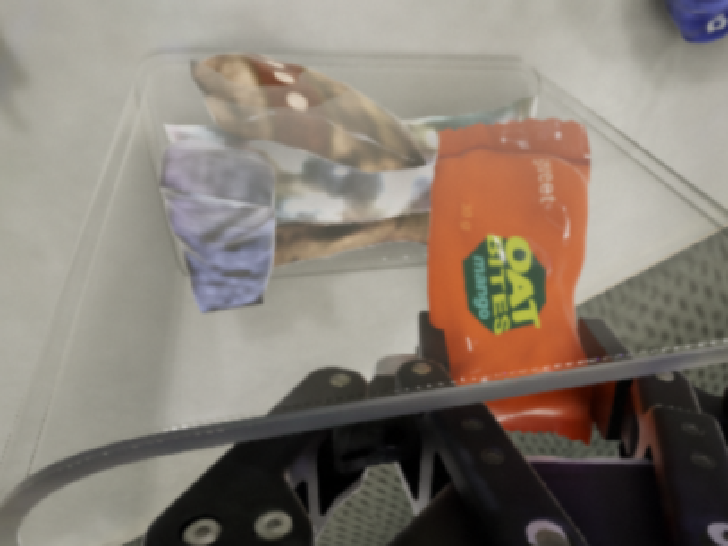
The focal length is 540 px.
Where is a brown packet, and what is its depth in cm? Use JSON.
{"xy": [254, 67], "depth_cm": 15.1}
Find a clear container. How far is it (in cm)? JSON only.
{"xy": [333, 310], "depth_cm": 8.1}
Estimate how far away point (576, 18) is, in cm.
19.3
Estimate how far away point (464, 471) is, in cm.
8.6
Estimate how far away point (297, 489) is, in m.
0.103
